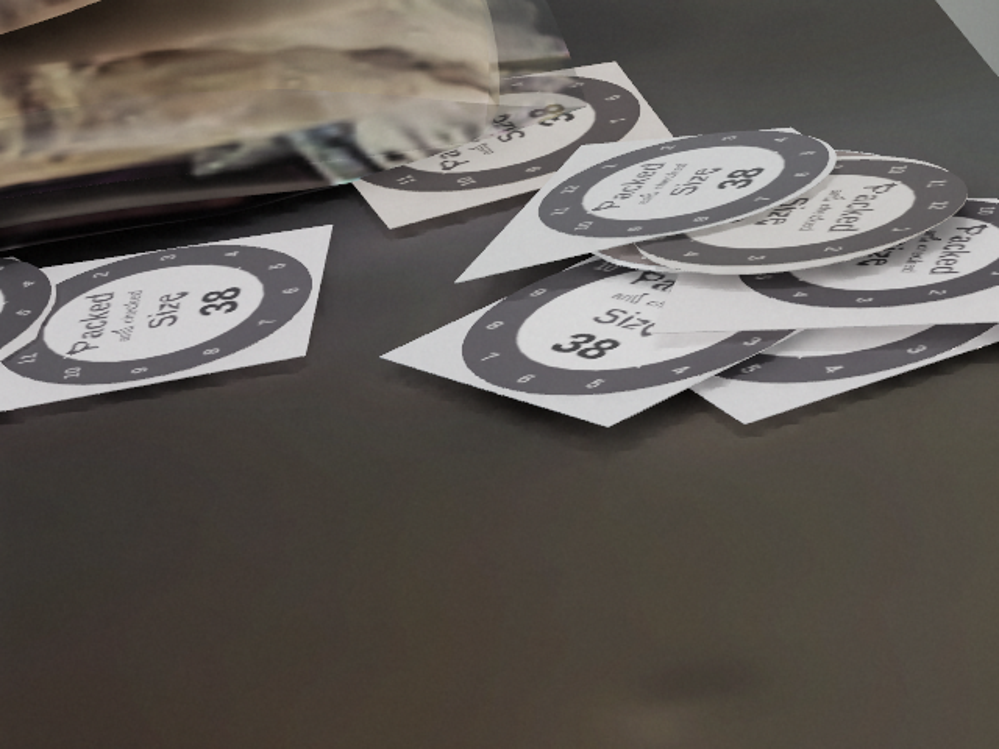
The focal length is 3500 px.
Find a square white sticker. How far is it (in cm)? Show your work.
Location: (598, 200)
Edges: (516, 214), (830, 146)
Apparent size = √((830 - 516)² + (214 - 146)²) = 321 px
True size ≈ 5.2 cm
Depth = focal length × true size / apparent size = 3500 × 5.2 / 321 = 56.7 cm
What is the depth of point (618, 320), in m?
0.525
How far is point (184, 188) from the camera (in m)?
0.593
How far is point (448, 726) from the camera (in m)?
0.432
